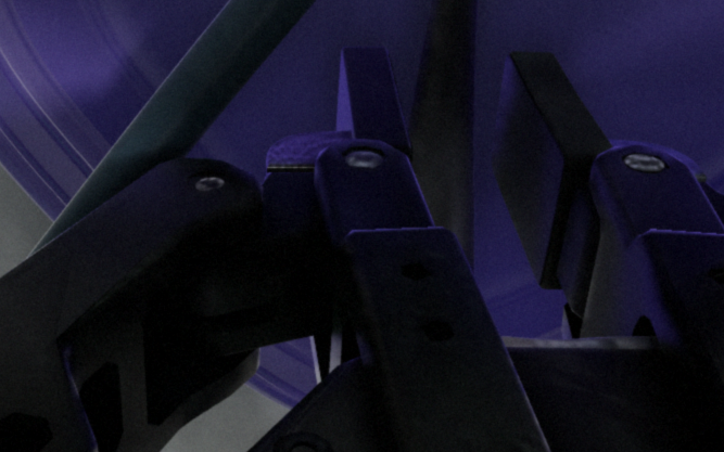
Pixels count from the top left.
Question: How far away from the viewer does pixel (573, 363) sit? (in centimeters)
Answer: 9.8 cm

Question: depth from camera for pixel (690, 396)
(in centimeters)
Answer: 9.1 cm

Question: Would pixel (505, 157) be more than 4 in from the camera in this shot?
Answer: yes

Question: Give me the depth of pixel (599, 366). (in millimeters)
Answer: 98 mm

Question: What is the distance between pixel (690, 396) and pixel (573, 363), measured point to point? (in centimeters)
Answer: 1.1 cm

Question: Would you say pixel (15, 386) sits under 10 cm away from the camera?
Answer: yes

